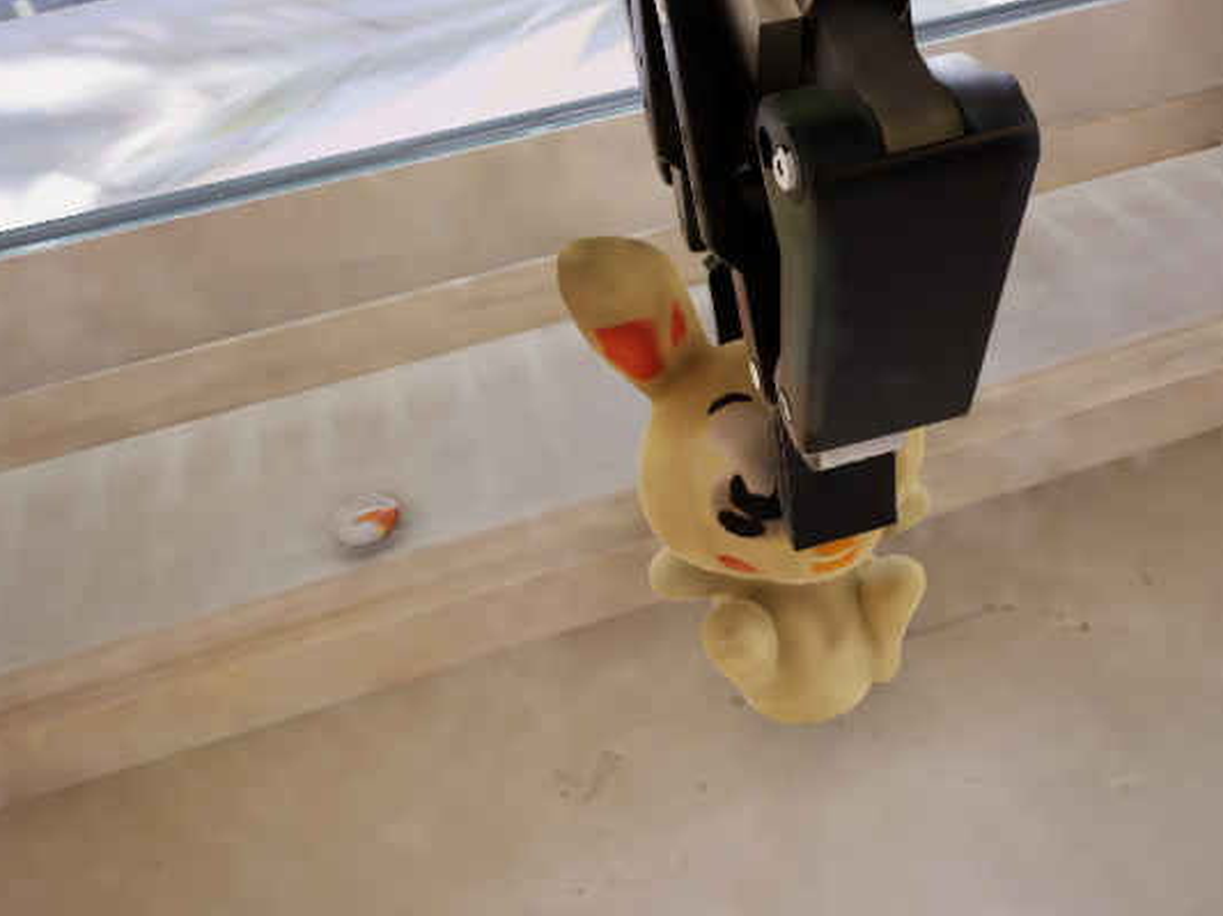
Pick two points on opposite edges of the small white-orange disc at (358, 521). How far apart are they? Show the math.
Physical size ≈ 1.6 cm
Edges: (332, 530), (396, 509)
Size in the image = √((396 − 332)² + (530 − 509)²) = 67 px
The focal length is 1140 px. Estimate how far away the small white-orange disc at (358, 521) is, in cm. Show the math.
Distance from the camera = focal length × physical size ÷ size in the image = 1140 × 1.6 ÷ 67 = 27.2 cm
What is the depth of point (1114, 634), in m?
0.318
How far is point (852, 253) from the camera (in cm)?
12.9
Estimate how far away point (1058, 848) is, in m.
0.271
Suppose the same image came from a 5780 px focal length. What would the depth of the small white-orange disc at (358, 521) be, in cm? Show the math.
Distance from the camera = focal length × physical size ÷ size in the image = 5780 × 1.6 ÷ 67 = 138.0 cm
